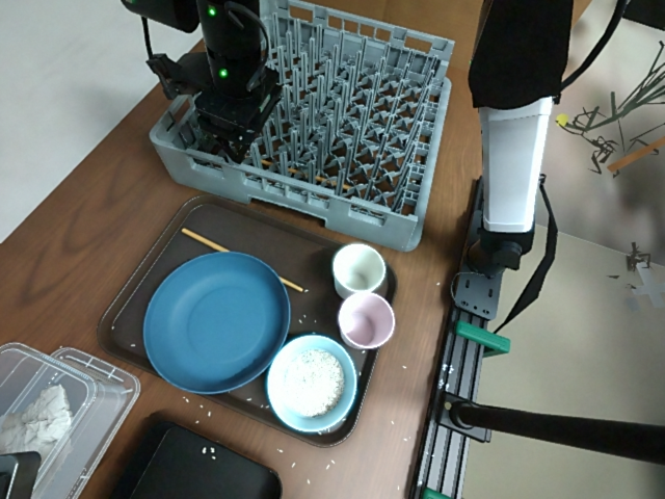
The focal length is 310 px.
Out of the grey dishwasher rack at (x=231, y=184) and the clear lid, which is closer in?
Going with the clear lid.
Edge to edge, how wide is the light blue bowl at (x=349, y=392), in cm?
Something like 12.0 cm.
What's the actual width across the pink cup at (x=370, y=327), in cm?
About 8.1 cm, judging by the image.
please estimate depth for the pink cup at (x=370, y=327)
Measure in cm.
I'd estimate 49.6 cm.
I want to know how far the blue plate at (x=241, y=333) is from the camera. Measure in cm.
It's about 47.7 cm away.
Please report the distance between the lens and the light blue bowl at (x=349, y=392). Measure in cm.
Approximately 42.7 cm.
